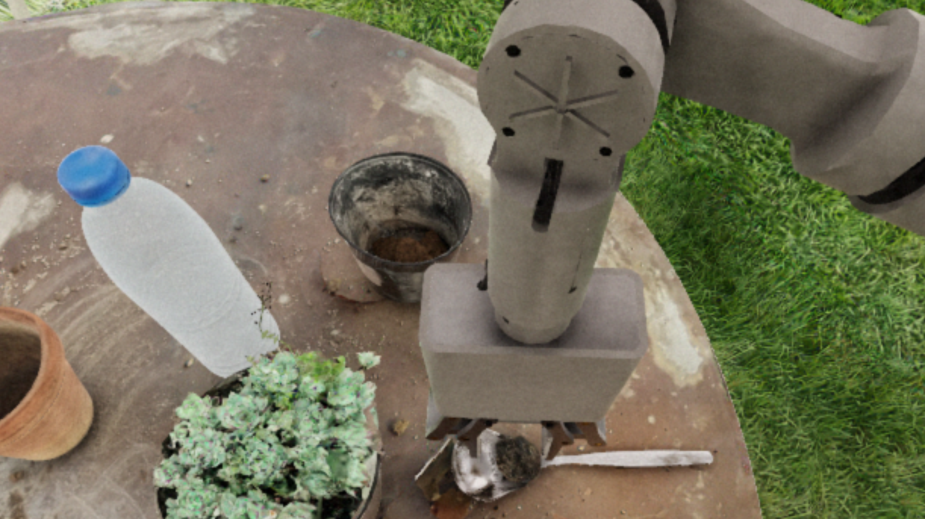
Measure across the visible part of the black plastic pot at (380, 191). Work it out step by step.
True size: about 11.2 cm
Opposite edges: (352, 252), (464, 185)
Apparent size = sqrt((464 - 352)^2 + (252 - 185)^2) = 131 px
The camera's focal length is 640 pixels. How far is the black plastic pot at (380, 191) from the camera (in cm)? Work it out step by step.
Depth = focal length * true size / apparent size = 640 * 11.2 / 131 = 54.7 cm
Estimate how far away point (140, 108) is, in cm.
72.1
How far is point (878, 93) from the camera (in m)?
0.17
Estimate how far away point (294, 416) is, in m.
0.40
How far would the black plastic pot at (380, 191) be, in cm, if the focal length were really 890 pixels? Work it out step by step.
Depth = focal length * true size / apparent size = 890 * 11.2 / 131 = 76.1 cm
